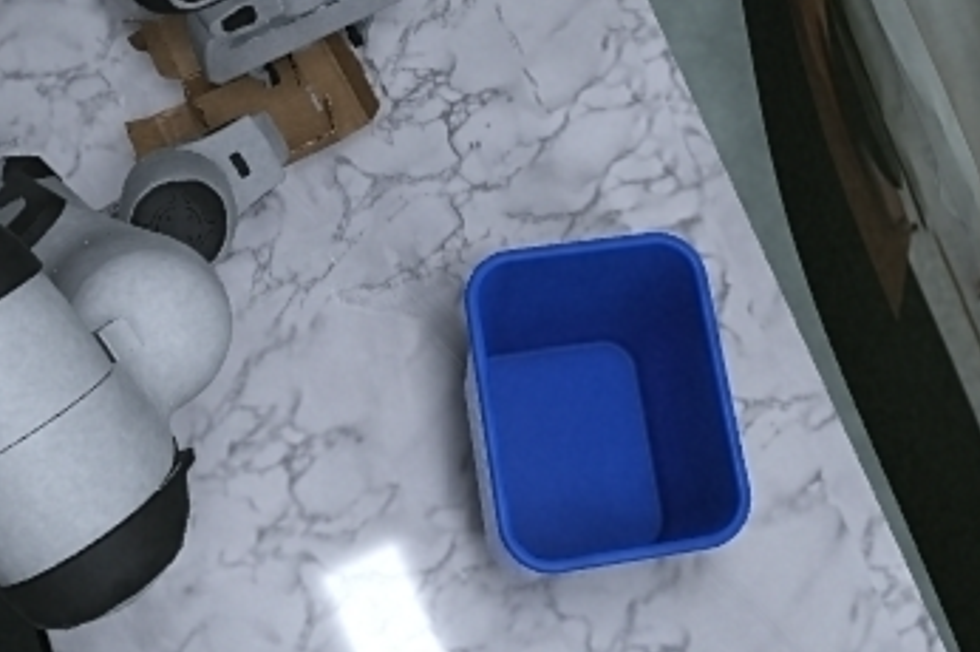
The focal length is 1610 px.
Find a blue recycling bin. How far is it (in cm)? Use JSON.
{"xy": [641, 429], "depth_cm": 142.5}
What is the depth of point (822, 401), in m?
1.46
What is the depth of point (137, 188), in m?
1.17
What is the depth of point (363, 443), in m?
1.39
